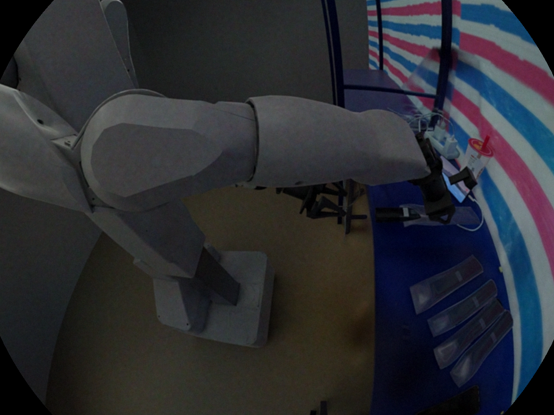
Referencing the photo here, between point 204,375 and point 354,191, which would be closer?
point 204,375

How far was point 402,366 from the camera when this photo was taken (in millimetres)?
280

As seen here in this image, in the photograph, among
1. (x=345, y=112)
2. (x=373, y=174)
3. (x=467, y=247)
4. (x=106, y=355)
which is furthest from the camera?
(x=106, y=355)

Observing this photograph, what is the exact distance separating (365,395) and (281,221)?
4.118 ft

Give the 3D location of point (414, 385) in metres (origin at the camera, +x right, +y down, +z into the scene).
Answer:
(0.270, 0.350, 0.245)

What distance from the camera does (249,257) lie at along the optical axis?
3.622ft

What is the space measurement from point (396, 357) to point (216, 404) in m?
1.09

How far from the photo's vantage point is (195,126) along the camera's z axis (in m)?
0.14

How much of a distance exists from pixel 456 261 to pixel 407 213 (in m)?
0.19

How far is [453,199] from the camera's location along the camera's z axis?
496mm

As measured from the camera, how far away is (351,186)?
1.56m

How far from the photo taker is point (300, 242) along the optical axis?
138.7 cm

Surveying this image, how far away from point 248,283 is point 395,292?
76.1cm

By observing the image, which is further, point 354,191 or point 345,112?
point 354,191

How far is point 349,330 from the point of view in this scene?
3.136ft

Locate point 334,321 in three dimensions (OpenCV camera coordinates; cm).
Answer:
(31.7, 62.4, 100.7)

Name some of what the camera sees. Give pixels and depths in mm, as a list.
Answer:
- cup (478, 149): 380 mm
- dark cylinder (407, 213): 446 mm
- clear plastic sleeve (463, 212): 383 mm
- black elongated block (382, 215): 470 mm

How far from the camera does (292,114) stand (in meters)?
0.18
